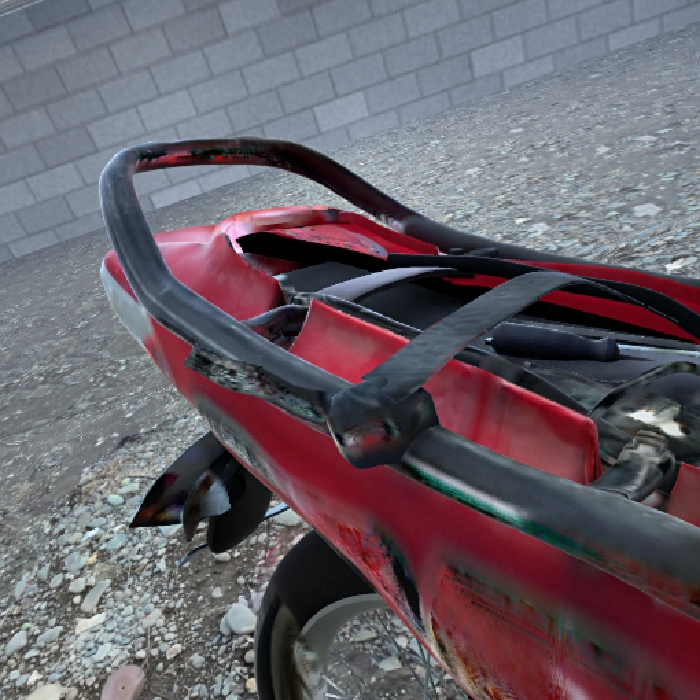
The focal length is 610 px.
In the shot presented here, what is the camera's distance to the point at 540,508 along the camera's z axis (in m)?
0.186

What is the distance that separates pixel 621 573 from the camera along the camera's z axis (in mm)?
171

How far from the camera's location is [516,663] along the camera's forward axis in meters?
0.221

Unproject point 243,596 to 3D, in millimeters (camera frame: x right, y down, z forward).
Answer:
(-195, 452, 1101)

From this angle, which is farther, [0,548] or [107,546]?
[0,548]

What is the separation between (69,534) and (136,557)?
0.232 m

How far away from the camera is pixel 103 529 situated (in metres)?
1.392

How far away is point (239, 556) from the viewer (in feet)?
3.924

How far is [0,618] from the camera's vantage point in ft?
4.104

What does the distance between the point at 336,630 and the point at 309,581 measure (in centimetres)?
7.9

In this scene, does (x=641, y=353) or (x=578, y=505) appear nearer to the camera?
(x=578, y=505)

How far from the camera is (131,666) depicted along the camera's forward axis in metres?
1.043

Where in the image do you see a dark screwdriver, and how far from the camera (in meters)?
(522, 334), 0.355 meters

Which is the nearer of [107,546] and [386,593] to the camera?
[386,593]

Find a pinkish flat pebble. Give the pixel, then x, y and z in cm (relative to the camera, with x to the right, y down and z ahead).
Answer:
(117, 696), at (-39.0, 58.1, 100.5)

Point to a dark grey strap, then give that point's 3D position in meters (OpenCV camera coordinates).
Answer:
(357,416), at (0.003, 0.023, 0.212)

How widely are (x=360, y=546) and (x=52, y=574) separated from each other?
1.293 m

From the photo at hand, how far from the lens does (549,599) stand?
213 millimetres

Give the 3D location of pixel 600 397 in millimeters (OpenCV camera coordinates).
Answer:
(123, 23, 297)

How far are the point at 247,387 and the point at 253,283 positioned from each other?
0.473ft
